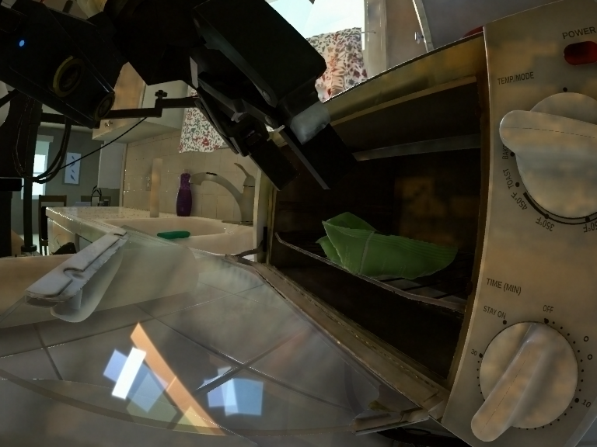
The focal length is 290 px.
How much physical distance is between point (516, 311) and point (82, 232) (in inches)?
44.66

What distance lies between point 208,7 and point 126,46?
84 millimetres

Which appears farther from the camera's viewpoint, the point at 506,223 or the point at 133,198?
the point at 133,198

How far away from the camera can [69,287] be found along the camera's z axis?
9.2 cm

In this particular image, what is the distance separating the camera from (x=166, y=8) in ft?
0.37

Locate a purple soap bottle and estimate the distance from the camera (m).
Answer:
[186,198], 1.380 m

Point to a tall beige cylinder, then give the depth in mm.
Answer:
(156,166), 1207 mm

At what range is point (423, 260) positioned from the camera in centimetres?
16.2

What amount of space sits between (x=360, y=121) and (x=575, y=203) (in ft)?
0.72

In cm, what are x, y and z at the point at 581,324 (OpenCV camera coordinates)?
(8.3, 3.0, 5.0)

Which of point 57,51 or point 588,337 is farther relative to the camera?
point 57,51

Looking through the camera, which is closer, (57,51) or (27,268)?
(57,51)

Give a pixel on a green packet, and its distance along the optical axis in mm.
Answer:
[379, 251], 170 mm

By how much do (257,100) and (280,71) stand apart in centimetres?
2.7

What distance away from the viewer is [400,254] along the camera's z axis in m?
0.17

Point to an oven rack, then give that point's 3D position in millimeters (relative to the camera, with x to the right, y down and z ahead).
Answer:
(374, 281), at (47, 36, 169)

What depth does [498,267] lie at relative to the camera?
3.21 inches

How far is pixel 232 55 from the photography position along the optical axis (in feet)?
0.32

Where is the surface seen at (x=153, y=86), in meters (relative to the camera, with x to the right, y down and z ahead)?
(-0.757, -0.716, 1.237)

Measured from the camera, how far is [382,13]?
846 millimetres

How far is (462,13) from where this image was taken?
1.141 feet
